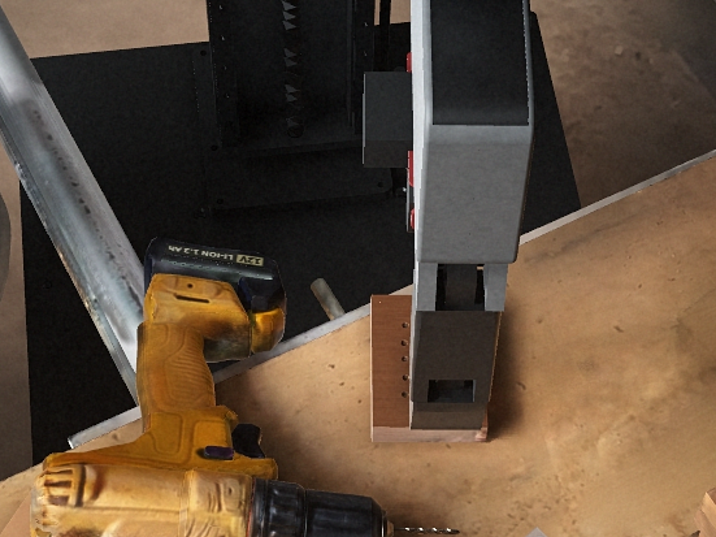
> Straight-line distance, the yellow cordless drill at <215, 470> to the spot at pixel <160, 429> in inches? Answer in a sentence.
The straight-line distance between the yellow cordless drill at <215, 470> and the spot at pixel <160, 429> is 1.5 in.
> Depth reading at the spot at pixel <220, 403> in inches? Answer in a sentence.
The spot at pixel <220, 403> has a depth from the camera of 42.7 in.
> With the spot at pixel <519, 89> as zero, what's the depth of the spot at pixel <673, 514> in inches? Answer in a sentence.
Compared with the spot at pixel <519, 89>, the spot at pixel <673, 514> is farther from the lens by 11.9 in.
> camera to the yellow cordless drill at <215, 470> distance pls
Measure in inches. Answer in a sentence.
By my estimate, the yellow cordless drill at <215, 470> is 40.1 in from the camera.
> From the camera, how far is the spot at pixel <428, 493> in inches? Answer in a sentence.
The range from the camera to the spot at pixel <428, 493> is 41.6 in.
> Estimate depth: the spot at pixel <247, 493>. Measure in inches. Answer in a sentence.
From where the picture was taken, the spot at pixel <247, 493> is about 39.3 in away.
